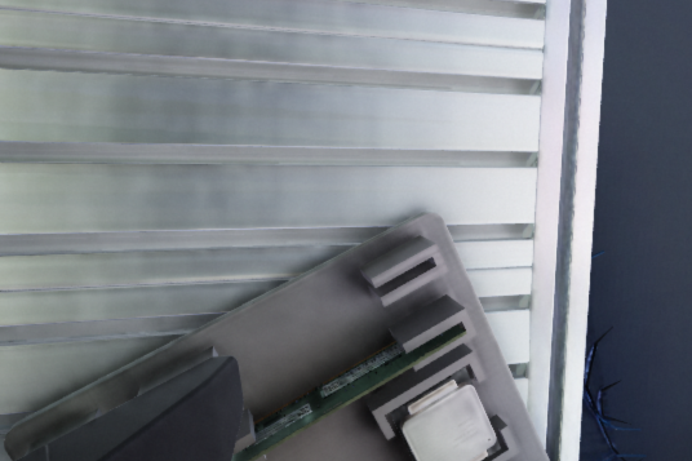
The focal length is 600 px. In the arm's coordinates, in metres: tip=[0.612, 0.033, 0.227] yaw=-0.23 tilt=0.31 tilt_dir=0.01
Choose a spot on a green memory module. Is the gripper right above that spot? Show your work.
Green memory module: at (275, 422)
Where the gripper would land: (317, 209)
Error right in the image ≈ -0.033 m
Error up in the image ≈ -0.093 m
Image right, in the arm's axes = (cos(yaw), sin(yaw)) = (cos(-0.23), sin(-0.23)) = (0.974, -0.228)
Image up, in the arm's axes = (-sin(yaw), cos(yaw)) = (0.228, 0.974)
Move = error right × image right + error up × image up = -0.033 × (0.974, -0.228) + (-0.093) × (0.228, 0.974) = (-0.053, -0.083) m
New position = tip + move = (0.612, 0.033) + (-0.053, -0.083) = (0.559, -0.050) m
Distance to move = √((-0.053)² + (-0.083)²) = 0.098 m
Lined up (within 0.02 m)? 0.098 ≥ 0.02, so no
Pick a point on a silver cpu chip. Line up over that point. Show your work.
Silver cpu chip: at (442, 417)
Where the gripper would land: (317, 209)
Error right in the image ≈ 0.048 m
Error up in the image ≈ -0.110 m
Image right, in the arm's axes = (cos(yaw), sin(yaw)) = (cos(-0.23), sin(-0.23)) = (0.974, -0.228)
Image up, in the arm's axes = (-sin(yaw), cos(yaw)) = (0.228, 0.974)
Move = error right × image right + error up × image up = 0.048 × (0.974, -0.228) + (-0.110) × (0.228, 0.974) = (0.022, -0.118) m
New position = tip + move = (0.612, 0.033) + (0.022, -0.118) = (0.634, -0.085) m
Distance to move = √(0.022² + (-0.118)²) = 0.120 m
Lined up before the move (within 0.02 m)? 0.120 ≥ 0.02, so no
